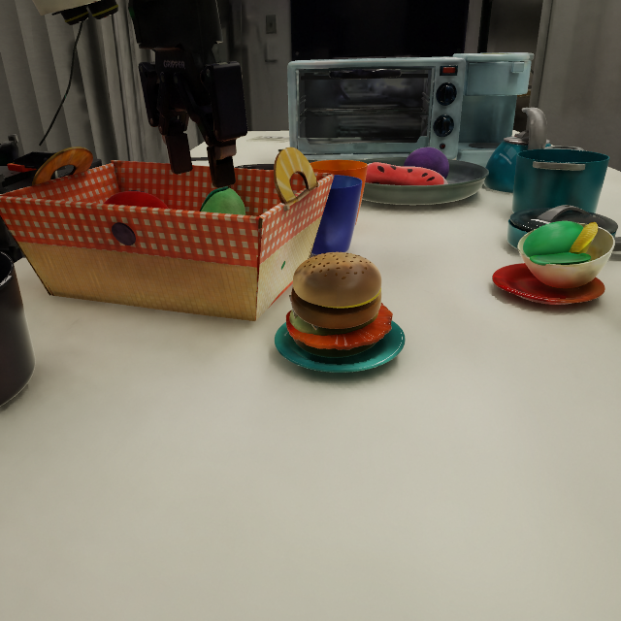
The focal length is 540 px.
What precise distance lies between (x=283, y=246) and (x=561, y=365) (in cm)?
24.1

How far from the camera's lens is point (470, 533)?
254 mm

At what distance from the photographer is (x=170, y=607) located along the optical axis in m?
0.222

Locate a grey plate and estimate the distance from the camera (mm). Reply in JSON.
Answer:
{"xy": [471, 174], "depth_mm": 916}

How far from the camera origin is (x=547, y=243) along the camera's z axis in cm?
48.8

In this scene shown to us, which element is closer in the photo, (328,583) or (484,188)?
(328,583)

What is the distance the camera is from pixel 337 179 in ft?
2.088

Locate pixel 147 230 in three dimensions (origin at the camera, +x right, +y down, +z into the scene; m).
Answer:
(-0.133, -0.065, 0.439)

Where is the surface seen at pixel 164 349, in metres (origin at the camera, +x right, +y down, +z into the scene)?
(-0.114, 0.031, 0.422)

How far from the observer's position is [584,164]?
0.669 metres

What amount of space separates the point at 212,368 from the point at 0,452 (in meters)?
0.141

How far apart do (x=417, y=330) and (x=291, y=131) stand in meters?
0.708

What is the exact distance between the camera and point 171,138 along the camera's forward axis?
21.06 inches

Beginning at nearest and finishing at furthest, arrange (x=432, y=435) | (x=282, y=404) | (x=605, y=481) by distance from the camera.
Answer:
(x=605, y=481)
(x=432, y=435)
(x=282, y=404)

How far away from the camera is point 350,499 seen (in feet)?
0.901

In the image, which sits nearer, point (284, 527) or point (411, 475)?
point (284, 527)

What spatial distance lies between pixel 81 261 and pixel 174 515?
0.296 m

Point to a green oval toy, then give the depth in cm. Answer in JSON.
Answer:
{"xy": [557, 239], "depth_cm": 48.7}

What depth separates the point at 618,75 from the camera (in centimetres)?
173.7

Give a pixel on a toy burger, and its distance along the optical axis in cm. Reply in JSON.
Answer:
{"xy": [322, 325], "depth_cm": 38.1}
